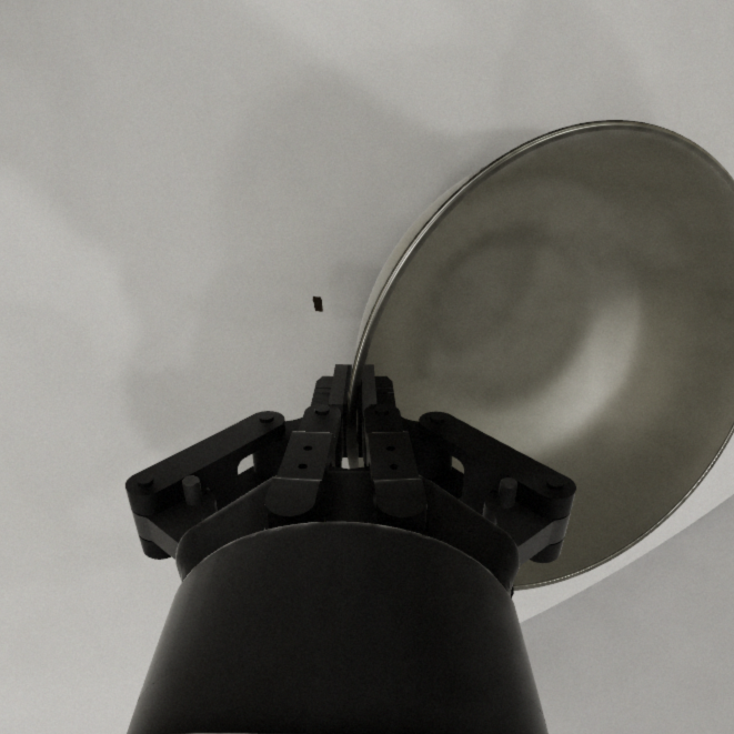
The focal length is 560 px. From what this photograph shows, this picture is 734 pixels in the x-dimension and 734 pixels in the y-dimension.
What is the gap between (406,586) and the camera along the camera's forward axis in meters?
0.09

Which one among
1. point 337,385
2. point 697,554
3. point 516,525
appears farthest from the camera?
point 697,554

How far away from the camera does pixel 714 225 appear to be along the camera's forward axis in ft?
0.74

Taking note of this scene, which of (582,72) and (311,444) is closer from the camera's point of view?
(311,444)

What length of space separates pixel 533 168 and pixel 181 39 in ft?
0.58

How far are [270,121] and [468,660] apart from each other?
238 mm

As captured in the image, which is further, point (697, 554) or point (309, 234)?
point (697, 554)

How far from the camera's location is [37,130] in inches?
8.46

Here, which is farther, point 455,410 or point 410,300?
point 455,410

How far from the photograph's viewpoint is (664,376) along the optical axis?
293mm

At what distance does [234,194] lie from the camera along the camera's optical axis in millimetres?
252

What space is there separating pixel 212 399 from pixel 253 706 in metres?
0.24

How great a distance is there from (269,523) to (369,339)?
0.241ft

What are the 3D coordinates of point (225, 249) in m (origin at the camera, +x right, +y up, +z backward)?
(-0.069, 0.056, -0.261)

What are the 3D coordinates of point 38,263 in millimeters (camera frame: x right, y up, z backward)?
(-163, 47, -240)

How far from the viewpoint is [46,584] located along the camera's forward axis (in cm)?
31.4

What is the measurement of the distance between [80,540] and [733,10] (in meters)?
0.56

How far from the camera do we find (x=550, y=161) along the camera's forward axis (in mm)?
233

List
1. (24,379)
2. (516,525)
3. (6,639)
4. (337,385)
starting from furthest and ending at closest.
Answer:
(6,639)
(24,379)
(337,385)
(516,525)

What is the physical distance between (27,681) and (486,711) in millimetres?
456

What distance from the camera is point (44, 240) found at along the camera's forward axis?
23.6 centimetres

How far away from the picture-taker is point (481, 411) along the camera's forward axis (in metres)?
0.31

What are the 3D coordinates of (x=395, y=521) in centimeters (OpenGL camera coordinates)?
(0.7, -3.6, -12.6)
